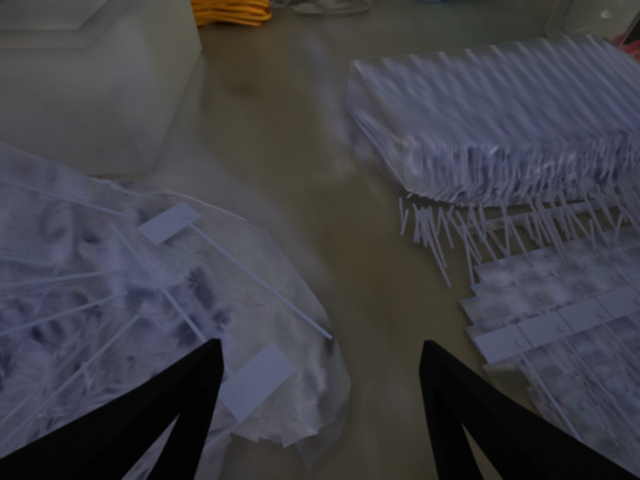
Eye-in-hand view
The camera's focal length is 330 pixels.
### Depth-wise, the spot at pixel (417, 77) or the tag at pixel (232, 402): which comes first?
the tag at pixel (232, 402)

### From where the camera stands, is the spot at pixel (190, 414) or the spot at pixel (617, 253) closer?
the spot at pixel (190, 414)

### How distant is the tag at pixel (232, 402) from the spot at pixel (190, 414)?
7.1 centimetres

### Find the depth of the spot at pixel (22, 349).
16.8 centimetres

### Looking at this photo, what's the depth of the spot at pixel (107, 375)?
17.4 centimetres

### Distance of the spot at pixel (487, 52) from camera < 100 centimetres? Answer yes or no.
yes

